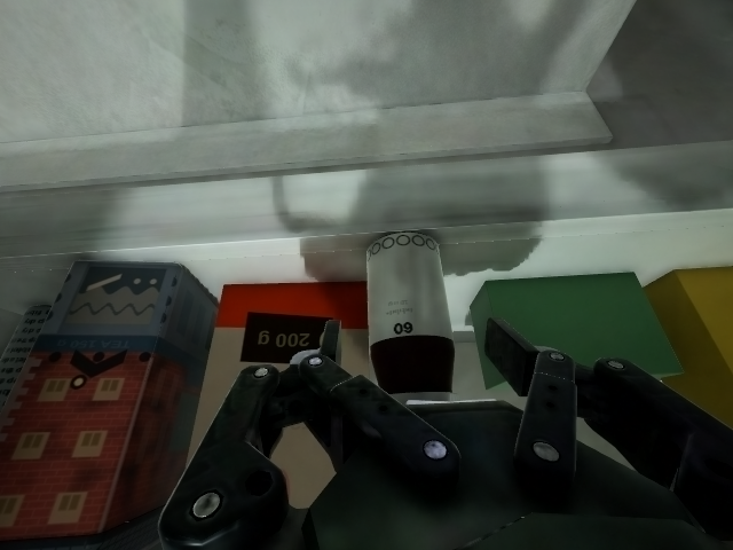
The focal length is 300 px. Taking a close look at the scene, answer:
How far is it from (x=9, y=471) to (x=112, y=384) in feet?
0.17

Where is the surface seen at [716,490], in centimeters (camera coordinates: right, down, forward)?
(7.7, 4.8, 6.6)

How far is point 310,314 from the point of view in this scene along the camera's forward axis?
0.23 m

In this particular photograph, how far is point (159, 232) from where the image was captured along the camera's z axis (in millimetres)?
201

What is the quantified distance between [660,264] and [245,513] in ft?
1.03

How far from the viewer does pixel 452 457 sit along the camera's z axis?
2.63 inches

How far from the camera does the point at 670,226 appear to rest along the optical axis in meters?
0.19

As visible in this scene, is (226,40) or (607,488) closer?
(607,488)

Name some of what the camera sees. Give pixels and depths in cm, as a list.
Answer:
- small white bottle (406, 327): 15.7 cm

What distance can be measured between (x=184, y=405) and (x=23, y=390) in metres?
0.09

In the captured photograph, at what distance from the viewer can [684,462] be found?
0.239ft

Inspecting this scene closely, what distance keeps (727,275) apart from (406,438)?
1.064ft

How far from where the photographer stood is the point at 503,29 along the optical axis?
0.56m

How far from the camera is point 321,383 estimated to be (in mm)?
100

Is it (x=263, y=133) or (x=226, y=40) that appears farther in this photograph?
(x=263, y=133)

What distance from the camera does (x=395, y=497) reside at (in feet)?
0.21

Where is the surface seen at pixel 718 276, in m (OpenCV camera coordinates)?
(0.279, 0.001, 0.238)

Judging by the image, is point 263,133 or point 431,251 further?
point 263,133
